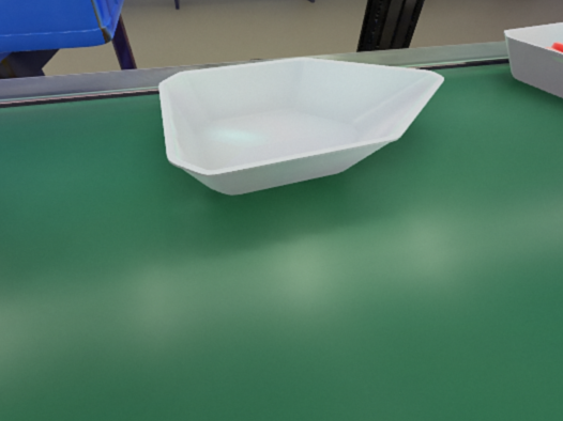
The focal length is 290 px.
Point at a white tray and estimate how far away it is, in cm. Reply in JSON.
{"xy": [248, 133], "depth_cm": 14.9}
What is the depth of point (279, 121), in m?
0.157
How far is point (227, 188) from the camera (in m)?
0.106
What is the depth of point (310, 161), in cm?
10.2
